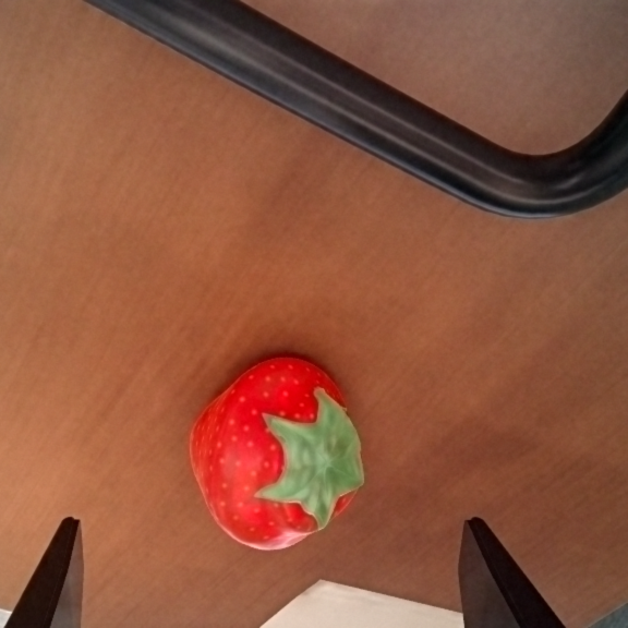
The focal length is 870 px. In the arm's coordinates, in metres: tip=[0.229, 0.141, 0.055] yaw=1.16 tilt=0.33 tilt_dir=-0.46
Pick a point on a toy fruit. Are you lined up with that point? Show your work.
Toy fruit: at (261, 442)
Going straight down, the gripper lands at: (261, 314)
Error right in the picture ≈ -0.001 m
Error up in the picture ≈ -0.010 m
Picture right, in the arm's axes = (cos(yaw), sin(yaw)) = (cos(1.16), sin(1.16)) = (0.399, 0.917)
Picture up, in the arm's axes = (-sin(yaw), cos(yaw)) = (-0.917, 0.399)
Move = error right · picture right + error up · picture up = -0.001 · (0.399, 0.917) + (-0.010) · (-0.917, 0.399) = (0.009, -0.005) m
Target = tip + move = (0.229, 0.141) + (0.009, -0.005) = (0.238, 0.136) m
Length of the move = √(0.009² + (-0.005)²) = 0.010 m
Lined up (within 0.02 m)? 0.010 < 0.02, so yes
